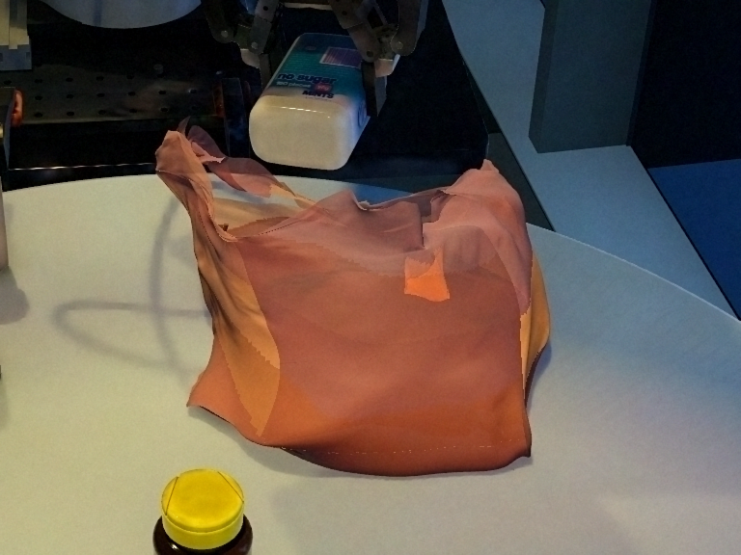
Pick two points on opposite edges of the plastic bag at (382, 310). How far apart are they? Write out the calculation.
True size ≈ 21.4 cm
Edge pixels: (200, 284), (548, 335)
Size in the image = √((548 - 200)² + (335 - 284)²) = 352 px
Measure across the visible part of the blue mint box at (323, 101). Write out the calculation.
True size ≈ 6.2 cm
Edge pixels: (261, 94), (366, 106)
Size in the image = √((366 - 261)² + (106 - 94)²) = 106 px
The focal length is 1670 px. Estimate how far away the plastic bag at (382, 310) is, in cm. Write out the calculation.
Depth = focal length · true size / size in the image = 1670 · 21.4 / 352 = 101.5 cm
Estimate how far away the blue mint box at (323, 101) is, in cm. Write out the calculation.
Depth = focal length · true size / size in the image = 1670 · 6.2 / 106 = 97.7 cm
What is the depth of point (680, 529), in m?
0.957
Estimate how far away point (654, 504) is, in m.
0.971
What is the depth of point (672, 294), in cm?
112.1
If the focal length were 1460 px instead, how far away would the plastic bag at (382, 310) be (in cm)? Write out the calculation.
Depth = focal length · true size / size in the image = 1460 · 21.4 / 352 = 88.8 cm
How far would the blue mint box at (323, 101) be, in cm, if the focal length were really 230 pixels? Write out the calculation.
Depth = focal length · true size / size in the image = 230 · 6.2 / 106 = 13.5 cm
